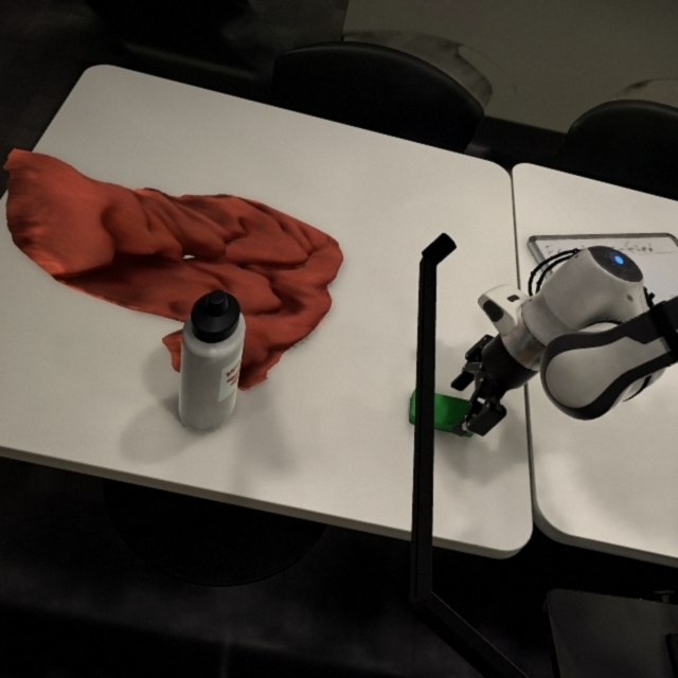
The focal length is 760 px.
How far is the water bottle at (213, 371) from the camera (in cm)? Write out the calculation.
Physical size ~ 7.9 cm
Edges: (180, 369), (239, 373)
Size in pixels = sqrt((239 - 180)**2 + (373 - 369)**2) = 59 px
Distance from the camera = focal length * physical size / size in pixels = 760 * 7.9 / 59 = 101.8 cm
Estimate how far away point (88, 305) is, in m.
1.16
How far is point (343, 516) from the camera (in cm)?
102.2
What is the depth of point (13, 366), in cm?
106.2
